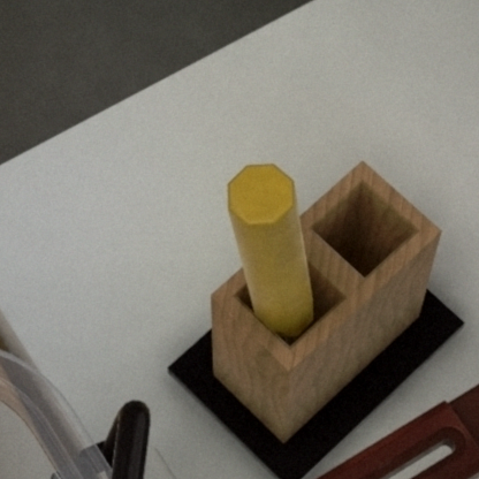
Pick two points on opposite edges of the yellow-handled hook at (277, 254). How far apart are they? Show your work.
Physical size ≈ 1.7 cm
Edge pixels: (240, 260), (304, 250)
Size in the image = sqrt((304 - 240)^2 + (260 - 250)^2) = 65 px
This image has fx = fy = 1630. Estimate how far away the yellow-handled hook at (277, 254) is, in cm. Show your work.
Distance from the camera = focal length * physical size / size in the image = 1630 * 1.7 / 65 = 42.6 cm
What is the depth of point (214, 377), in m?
0.52
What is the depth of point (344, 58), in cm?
57.4
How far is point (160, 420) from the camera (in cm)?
51.7
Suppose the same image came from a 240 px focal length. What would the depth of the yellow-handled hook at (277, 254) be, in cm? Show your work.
Distance from the camera = focal length * physical size / size in the image = 240 * 1.7 / 65 = 6.3 cm
